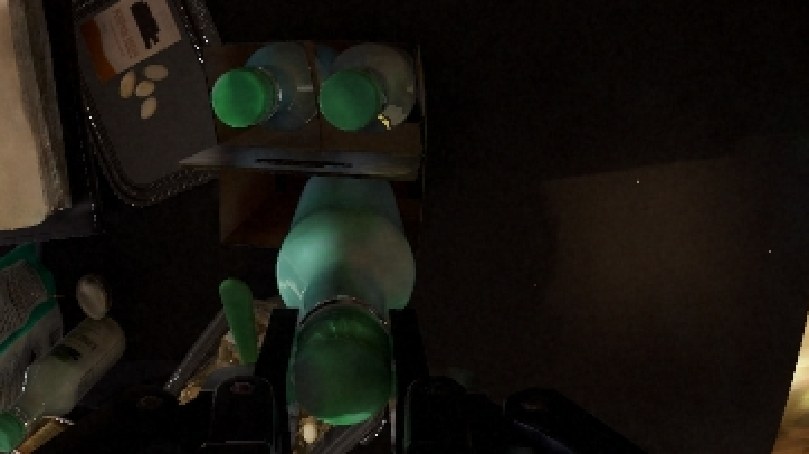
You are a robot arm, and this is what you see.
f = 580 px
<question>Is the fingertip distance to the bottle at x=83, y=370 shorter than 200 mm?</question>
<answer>Nope</answer>
